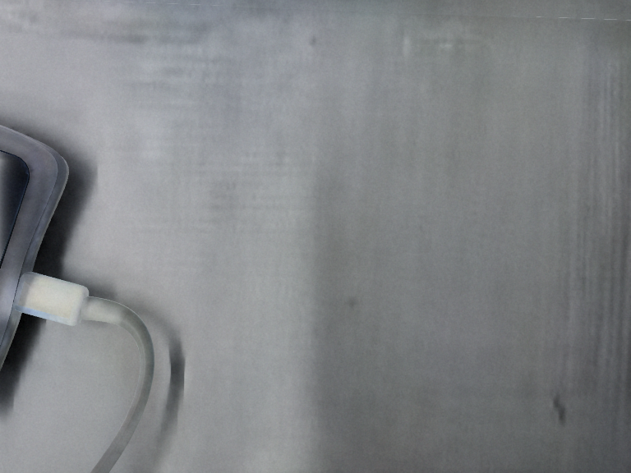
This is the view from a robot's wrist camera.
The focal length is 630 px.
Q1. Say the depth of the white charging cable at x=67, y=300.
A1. 16.4 centimeters

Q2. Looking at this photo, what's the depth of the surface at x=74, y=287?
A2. 16.5 centimeters

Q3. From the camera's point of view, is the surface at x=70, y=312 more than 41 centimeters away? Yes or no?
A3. no

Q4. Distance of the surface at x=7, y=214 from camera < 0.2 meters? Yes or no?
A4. yes

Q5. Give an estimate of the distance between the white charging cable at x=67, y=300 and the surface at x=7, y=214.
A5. 2.6 centimeters

